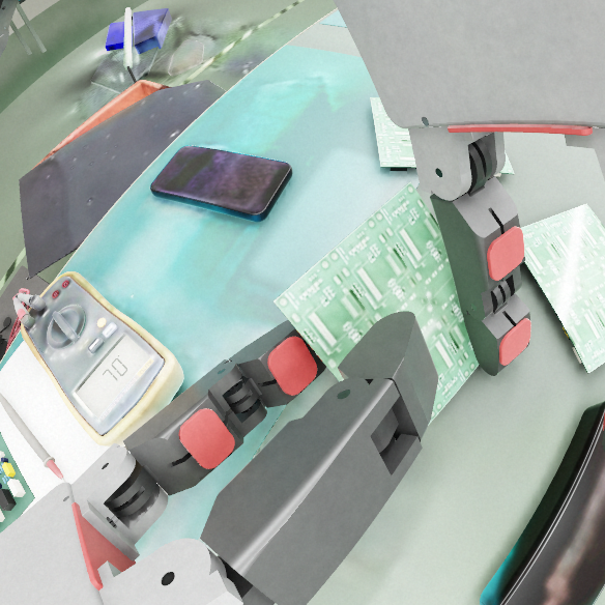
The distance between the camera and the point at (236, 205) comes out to 36.1 centimetres.
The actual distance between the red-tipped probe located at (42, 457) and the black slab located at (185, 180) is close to 31.1 centimetres.
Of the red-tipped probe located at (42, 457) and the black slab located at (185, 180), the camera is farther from the black slab.
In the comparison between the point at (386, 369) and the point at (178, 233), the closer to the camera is the point at (386, 369).
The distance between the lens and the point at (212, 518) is 11.4 centimetres.
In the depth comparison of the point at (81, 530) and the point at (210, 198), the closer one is the point at (81, 530).
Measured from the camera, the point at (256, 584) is 9.3 centimetres away.
